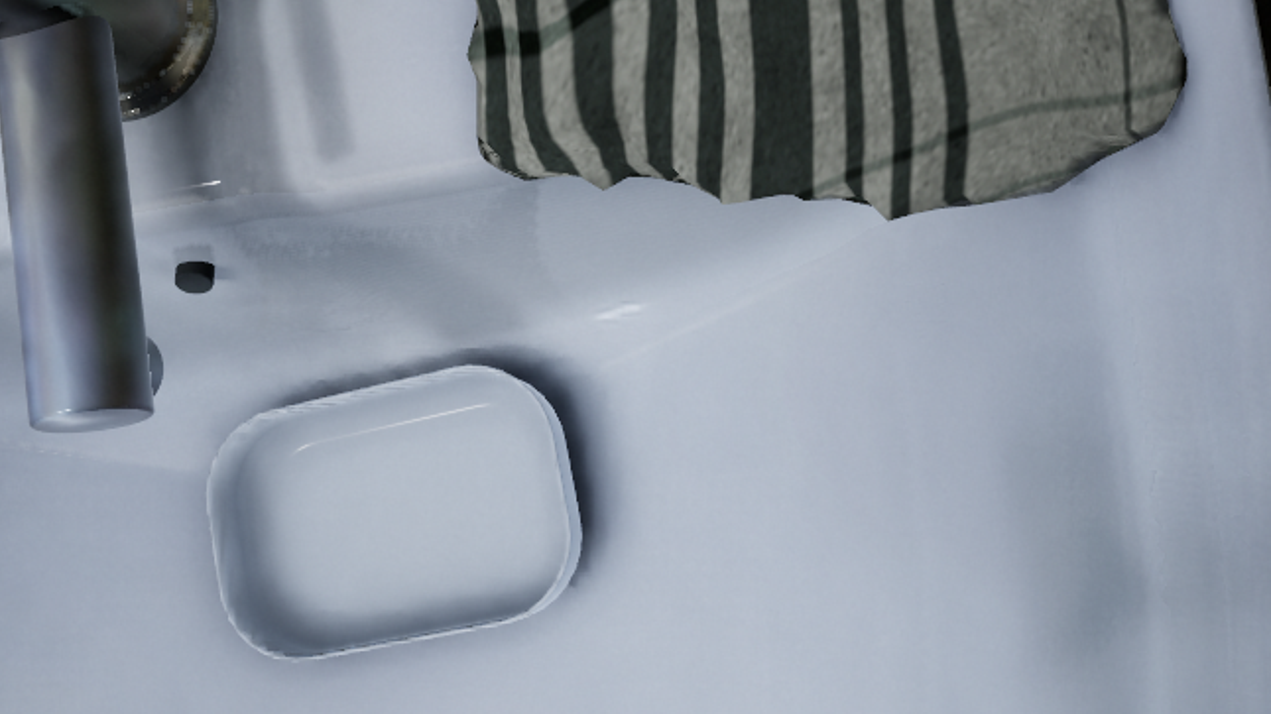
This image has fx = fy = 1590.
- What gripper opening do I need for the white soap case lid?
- Close to 3.2 in.
